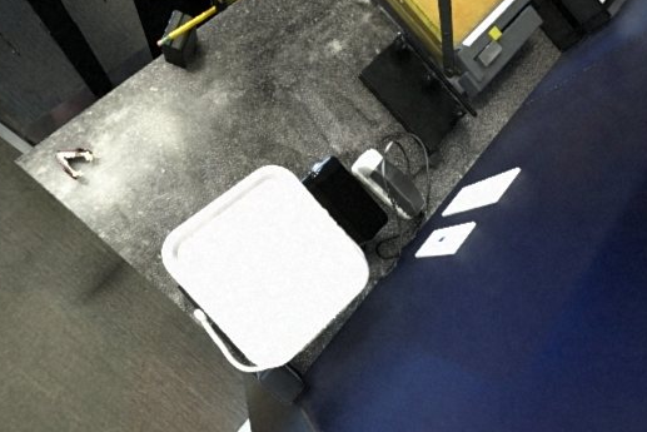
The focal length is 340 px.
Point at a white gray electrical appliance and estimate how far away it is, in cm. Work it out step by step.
Position in the image: (409, 194)
Opposite edges: (395, 165), (415, 216)
Span in the image = sqrt((415 - 395)^2 + (216 - 165)^2) = 55 px
Actual span: about 11.4 cm
Distance = focal length * actual span / span in the image = 340 * 11.4 / 55 = 70.5 cm
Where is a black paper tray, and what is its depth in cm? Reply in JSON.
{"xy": [576, 6], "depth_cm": 84.5}
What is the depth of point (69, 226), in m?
1.310
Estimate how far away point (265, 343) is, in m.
0.403
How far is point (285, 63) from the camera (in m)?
0.716
